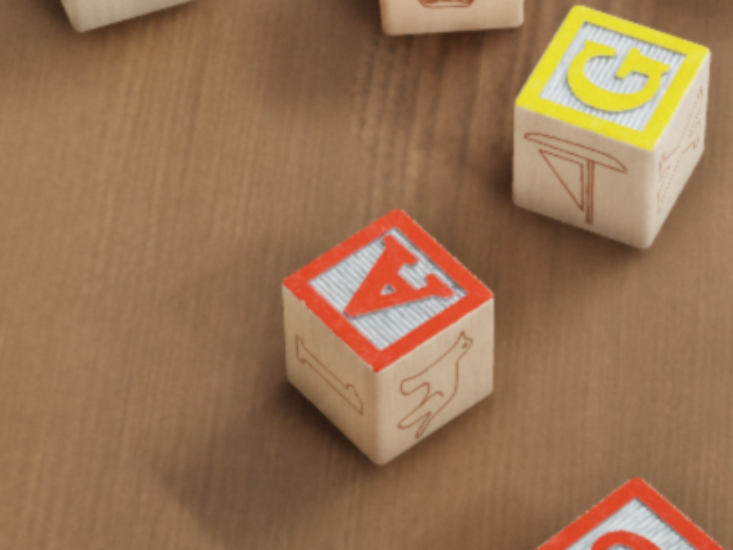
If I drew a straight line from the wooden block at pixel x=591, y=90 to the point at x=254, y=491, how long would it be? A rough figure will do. It's about 10 centimetres.
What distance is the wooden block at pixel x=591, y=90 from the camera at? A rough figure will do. Close to 78 centimetres.
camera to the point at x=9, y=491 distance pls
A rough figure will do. 76 centimetres from the camera.
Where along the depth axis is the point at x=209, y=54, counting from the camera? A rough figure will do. About 83 centimetres from the camera.
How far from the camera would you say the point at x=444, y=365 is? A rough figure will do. 76 centimetres or so.
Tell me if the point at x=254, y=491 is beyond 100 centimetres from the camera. No.
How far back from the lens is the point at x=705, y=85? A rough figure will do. Depth: 79 centimetres.
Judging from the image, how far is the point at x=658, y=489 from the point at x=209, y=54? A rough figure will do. Approximately 14 centimetres.
